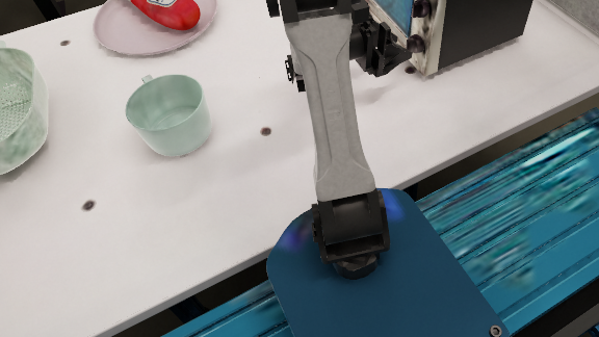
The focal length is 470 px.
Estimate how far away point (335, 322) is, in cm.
54.1
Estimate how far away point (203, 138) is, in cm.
81.9
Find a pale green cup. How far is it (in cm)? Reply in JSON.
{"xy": [182, 107], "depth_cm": 87.9}
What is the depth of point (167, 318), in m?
1.203
